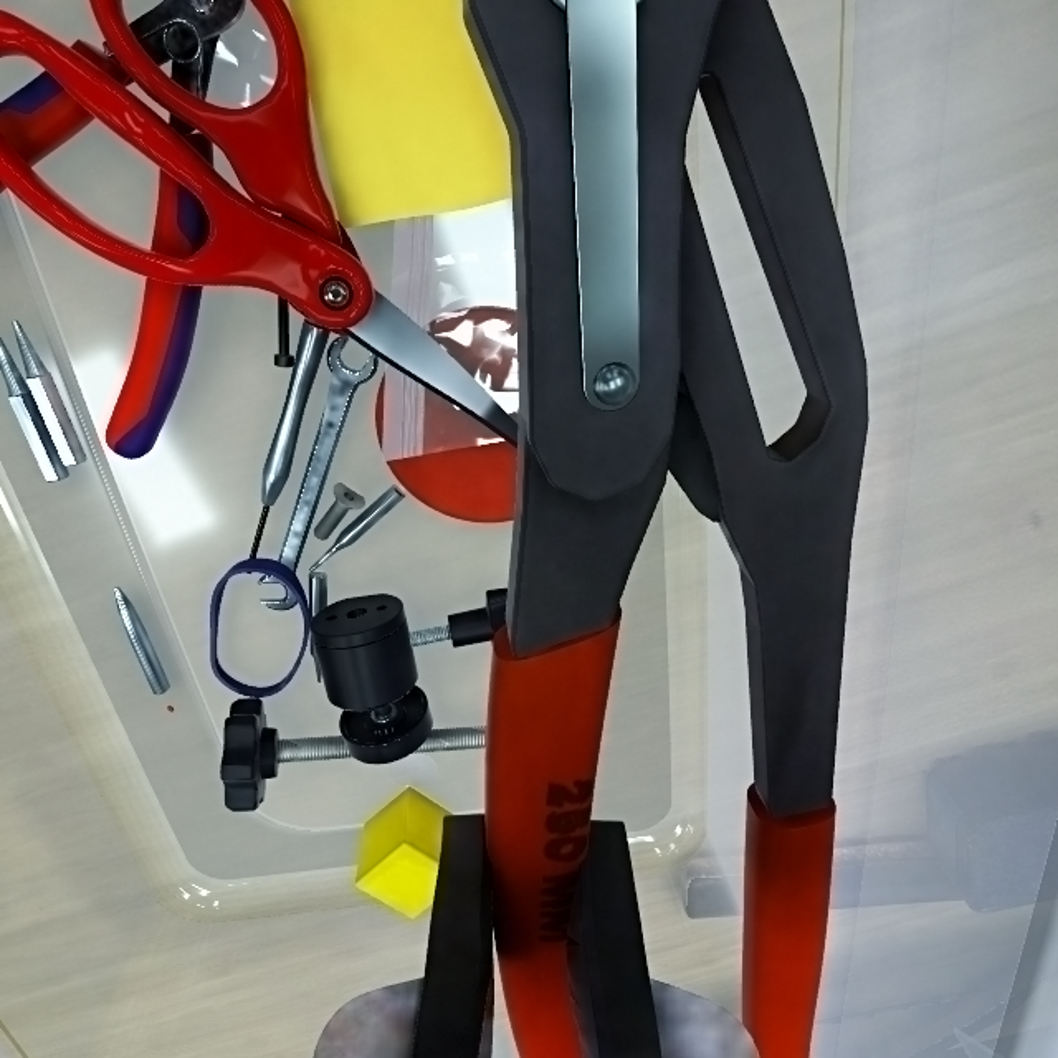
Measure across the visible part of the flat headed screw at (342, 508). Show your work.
True size ≈ 1.5 cm
Opposite edges: (331, 533), (351, 490)
Size in pixels = √((351 − 331)² + (533 − 490)²) = 47 px
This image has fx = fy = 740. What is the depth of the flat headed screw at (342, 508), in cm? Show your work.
Depth = focal length × true size / size in pixels = 740 × 1.5 / 47 = 23.6 cm
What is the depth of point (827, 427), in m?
0.082
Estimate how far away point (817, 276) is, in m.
0.074
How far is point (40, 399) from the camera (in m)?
0.203
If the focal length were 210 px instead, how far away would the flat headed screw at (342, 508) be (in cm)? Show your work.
Depth = focal length × true size / size in pixels = 210 × 1.5 / 47 = 6.7 cm
